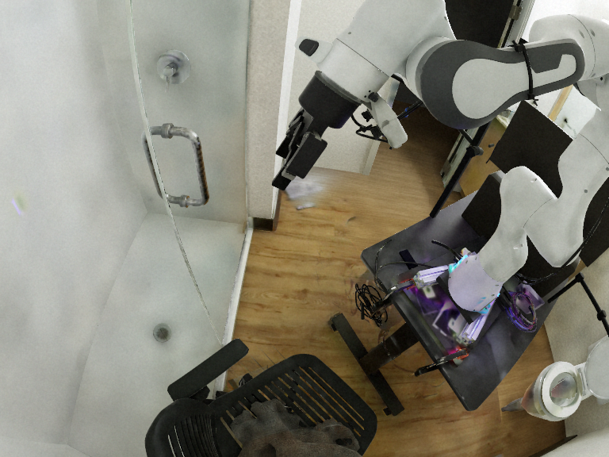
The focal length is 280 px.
Give me the depth of the glass shower door at [199, 61].

Approx. 553 mm

Relative to the camera, is the black chair at [193, 406] nearer than the grey towel at [342, 432]?

Yes

Which is the more distant of the point at [551, 270] and the point at [505, 274]?

The point at [551, 270]

Please report the distance between the lens and the point at [370, 89].

Approx. 317 mm

Okay, the point at [549, 140] versus the point at [485, 198]: which one's closer to the camera?

The point at [549, 140]

For this image, determine the depth of the point at [243, 455].

Approx. 613 mm

How far back from the lens is the point at [581, 191]?

Approx. 357 mm

